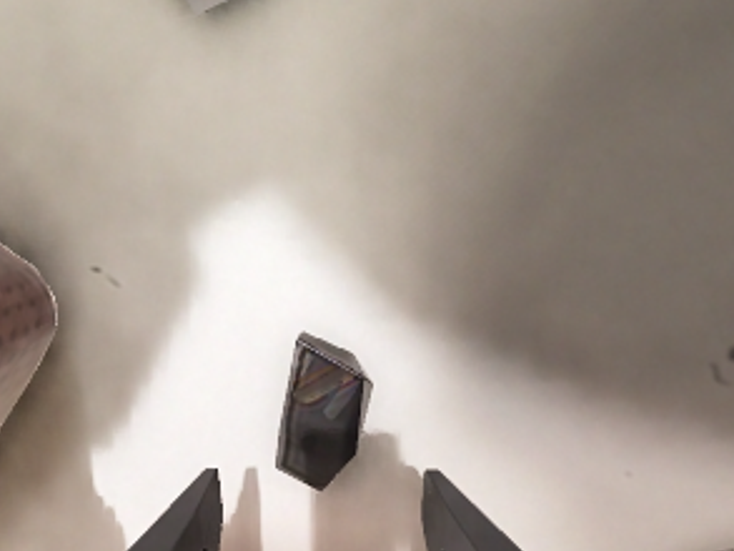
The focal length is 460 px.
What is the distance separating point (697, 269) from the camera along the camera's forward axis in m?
0.14

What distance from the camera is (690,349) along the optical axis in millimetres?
138

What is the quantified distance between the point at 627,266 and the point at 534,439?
5.3cm

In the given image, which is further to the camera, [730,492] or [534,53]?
[730,492]

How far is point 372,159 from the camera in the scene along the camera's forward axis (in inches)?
5.01

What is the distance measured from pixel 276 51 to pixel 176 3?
32 mm

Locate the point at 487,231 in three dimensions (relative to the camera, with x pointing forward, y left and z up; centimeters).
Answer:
(13.2, -3.0, 1.2)

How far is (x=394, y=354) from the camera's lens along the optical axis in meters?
0.14

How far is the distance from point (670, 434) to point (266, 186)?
0.13 m

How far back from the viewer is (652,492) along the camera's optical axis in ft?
0.48

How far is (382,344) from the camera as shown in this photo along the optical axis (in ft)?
0.45

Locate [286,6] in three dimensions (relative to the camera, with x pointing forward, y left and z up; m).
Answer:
(0.120, 0.023, 0.073)

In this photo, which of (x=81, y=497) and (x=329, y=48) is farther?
(x=81, y=497)

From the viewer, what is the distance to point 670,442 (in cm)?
14.3

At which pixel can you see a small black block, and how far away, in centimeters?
(321,366), 12.6 centimeters

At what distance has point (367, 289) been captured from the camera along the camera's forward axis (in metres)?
0.13
